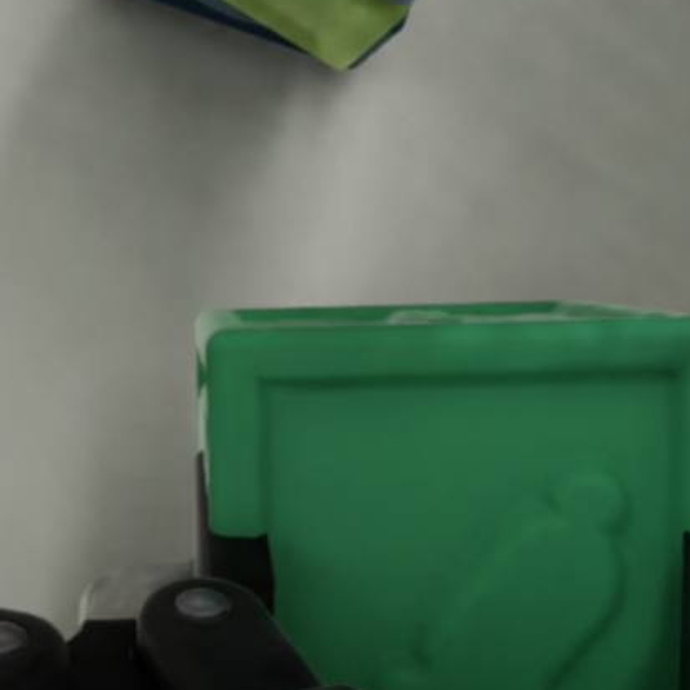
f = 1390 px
depth at pixel [101, 363] - 27.9 centimeters
depth at pixel [573, 411] - 14.7 centimeters
depth at pixel [299, 391] - 14.3 centimeters
depth at pixel [176, 533] - 28.4 centimeters
depth at pixel [149, 361] - 28.0 centimeters
depth at pixel [583, 553] - 14.7 centimeters
pixel [269, 65] depth (from camera) - 27.9 centimeters
